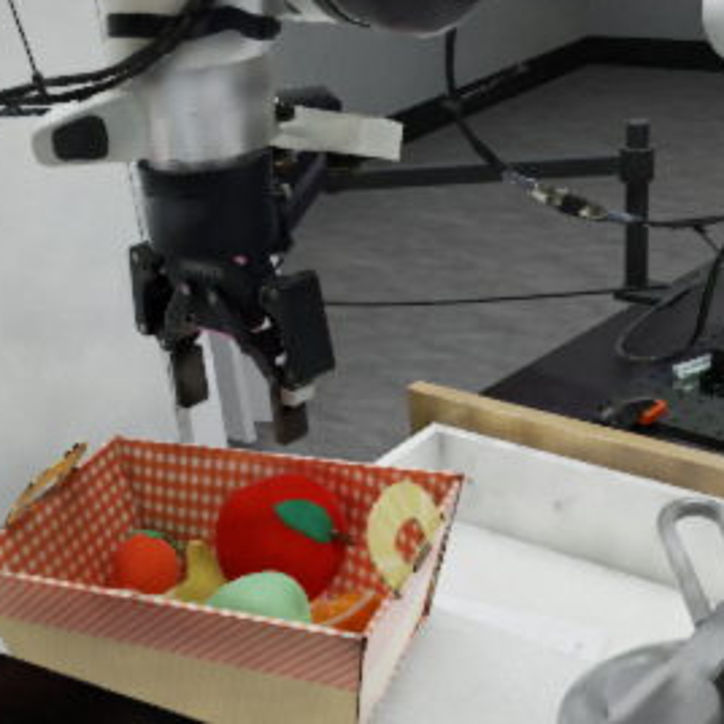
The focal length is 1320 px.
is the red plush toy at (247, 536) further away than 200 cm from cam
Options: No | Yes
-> No
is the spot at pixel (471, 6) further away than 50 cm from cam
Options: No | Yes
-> Yes
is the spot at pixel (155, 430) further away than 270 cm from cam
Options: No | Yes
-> No
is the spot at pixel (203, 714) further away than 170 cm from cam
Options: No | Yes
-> No
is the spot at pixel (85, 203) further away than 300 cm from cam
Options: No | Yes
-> No
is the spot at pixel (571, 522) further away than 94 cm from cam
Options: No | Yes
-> Yes
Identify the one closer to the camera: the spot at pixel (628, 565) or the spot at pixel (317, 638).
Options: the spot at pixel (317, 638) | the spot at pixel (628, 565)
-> the spot at pixel (317, 638)
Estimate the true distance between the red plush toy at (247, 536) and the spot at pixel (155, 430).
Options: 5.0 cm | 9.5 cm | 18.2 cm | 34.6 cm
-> 34.6 cm
